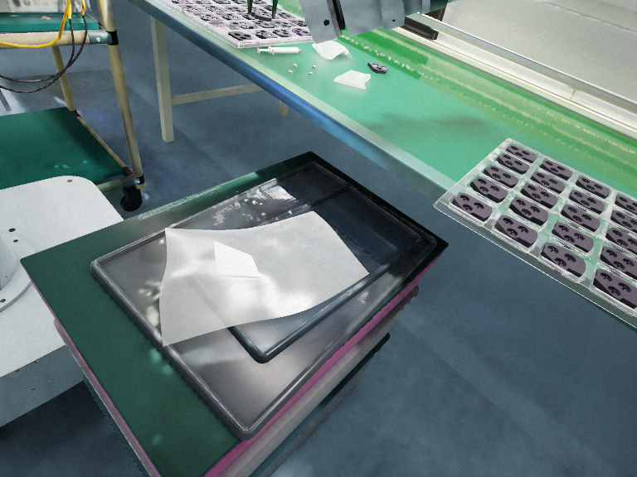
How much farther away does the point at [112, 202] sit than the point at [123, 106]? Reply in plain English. The gap is 0.281 m.
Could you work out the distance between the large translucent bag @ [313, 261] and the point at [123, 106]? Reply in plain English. Around 0.947 m.
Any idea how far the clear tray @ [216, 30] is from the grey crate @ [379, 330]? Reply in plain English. About 0.680 m apart.
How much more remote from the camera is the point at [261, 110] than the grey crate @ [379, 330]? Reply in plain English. Depth difference is 1.554 m.
